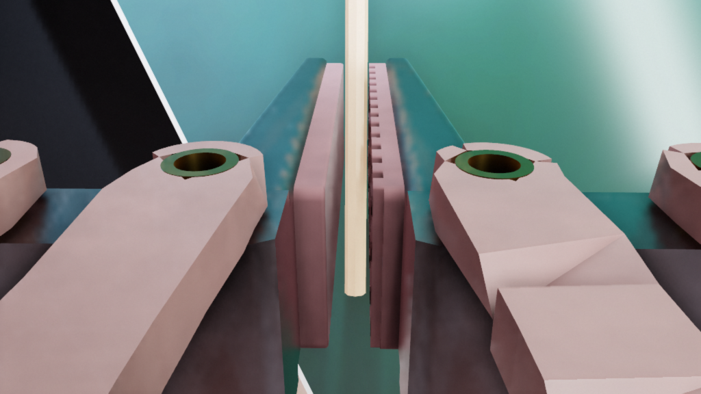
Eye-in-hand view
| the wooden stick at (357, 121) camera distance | 109 millimeters |
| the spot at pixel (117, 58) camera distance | 589 millimeters |
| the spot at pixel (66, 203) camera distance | 50 millimeters |
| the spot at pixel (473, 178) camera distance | 43 millimeters |
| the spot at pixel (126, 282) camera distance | 30 millimeters |
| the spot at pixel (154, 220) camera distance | 37 millimeters |
